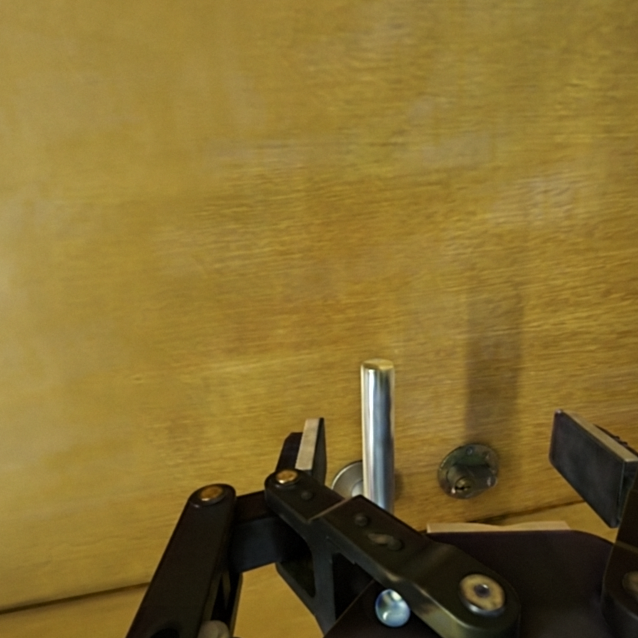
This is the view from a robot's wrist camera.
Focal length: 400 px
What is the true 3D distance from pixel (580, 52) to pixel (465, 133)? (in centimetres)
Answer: 8.0
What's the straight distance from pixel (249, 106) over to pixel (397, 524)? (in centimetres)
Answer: 21.8
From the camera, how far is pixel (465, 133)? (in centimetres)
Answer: 23.4
